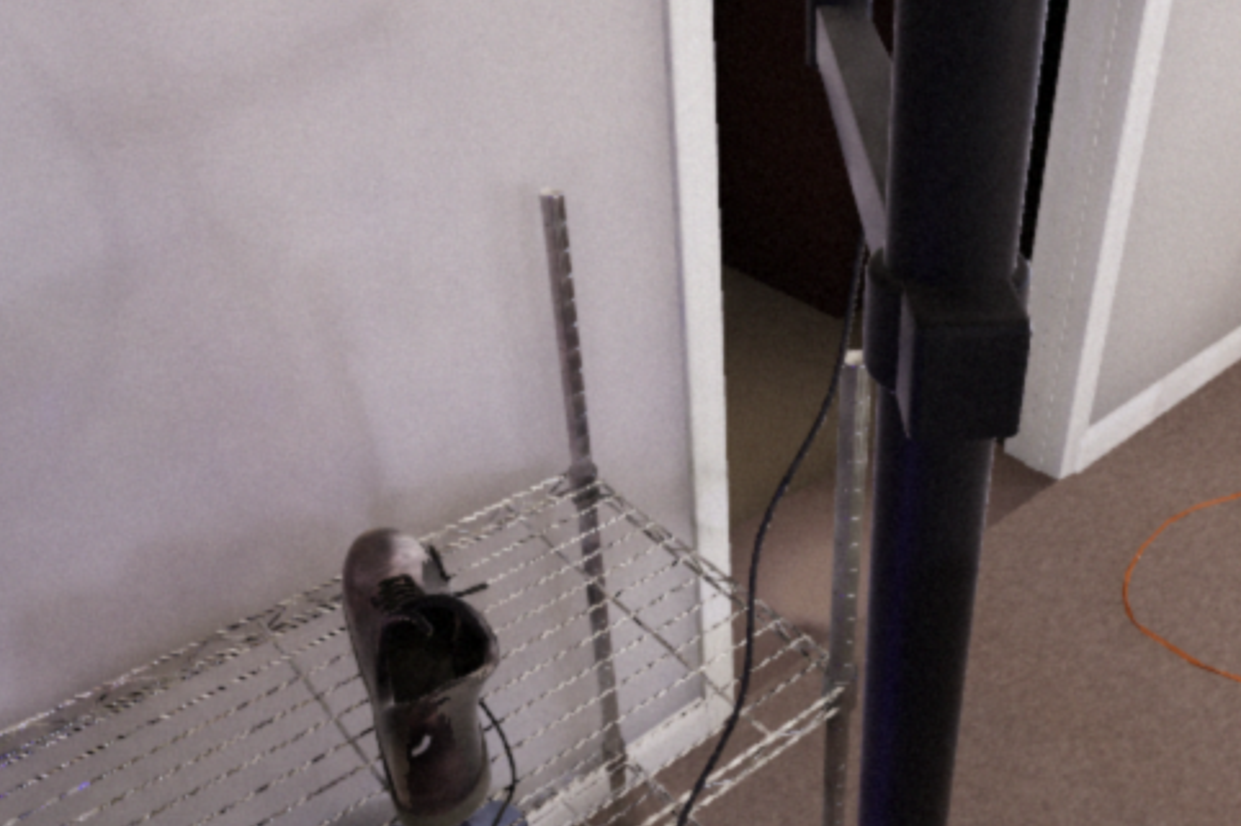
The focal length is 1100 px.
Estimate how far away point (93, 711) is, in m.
0.900
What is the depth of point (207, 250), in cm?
84.4
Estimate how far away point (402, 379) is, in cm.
101.1
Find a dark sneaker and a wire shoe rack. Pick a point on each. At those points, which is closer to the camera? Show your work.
Dark sneaker: pixel (428, 739), depth ≈ 73.2 cm
Wire shoe rack: pixel (567, 353), depth ≈ 104.4 cm
Compare the depths: 73.2 < 104.4
Closer to the camera: dark sneaker
